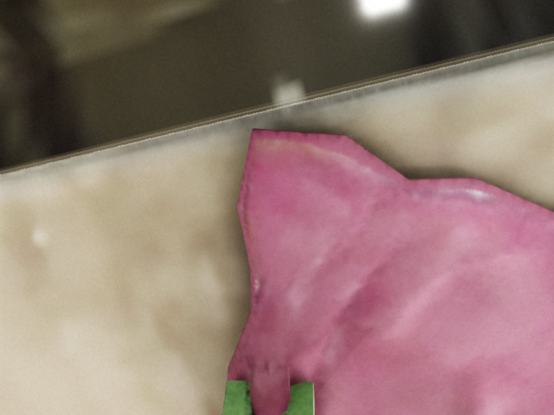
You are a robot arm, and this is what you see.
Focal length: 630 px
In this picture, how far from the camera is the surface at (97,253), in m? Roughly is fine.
0.17 metres.
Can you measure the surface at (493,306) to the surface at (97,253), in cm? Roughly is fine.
10 centimetres.
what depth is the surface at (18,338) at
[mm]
181 millimetres.
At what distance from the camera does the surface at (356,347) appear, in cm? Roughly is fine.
15 centimetres.
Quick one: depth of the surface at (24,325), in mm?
179 millimetres.
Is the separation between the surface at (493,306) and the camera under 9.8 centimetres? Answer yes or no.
No.
